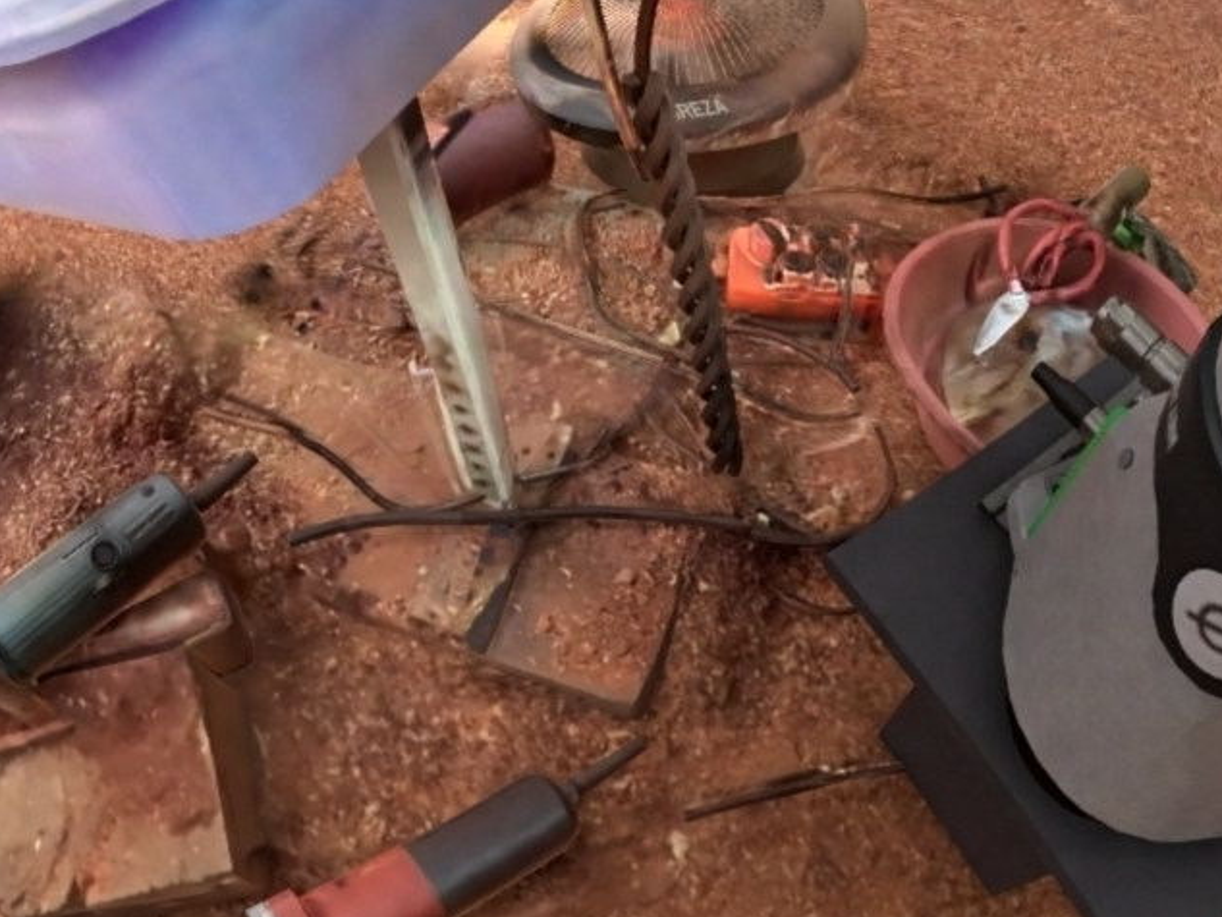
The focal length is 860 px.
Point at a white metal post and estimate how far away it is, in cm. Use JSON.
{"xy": [435, 298], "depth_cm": 43.9}
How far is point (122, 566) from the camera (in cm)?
51.3
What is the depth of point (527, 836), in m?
0.443
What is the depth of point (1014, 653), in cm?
26.4
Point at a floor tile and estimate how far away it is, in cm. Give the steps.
Location: (603, 653)
Endpoints: (515, 575), (673, 628)
Size in pixels = sqrt((673 - 515)**2 + (628 - 575)**2) = 167 px
Actual size ~ 11.1 cm
Distance from the camera = focal length * actual size / size in pixels = 860 * 11.1 / 167 = 57.2 cm
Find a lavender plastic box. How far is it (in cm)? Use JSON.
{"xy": [269, 64], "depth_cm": 14.0}
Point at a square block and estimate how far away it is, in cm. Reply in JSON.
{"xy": [151, 780], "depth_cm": 45.0}
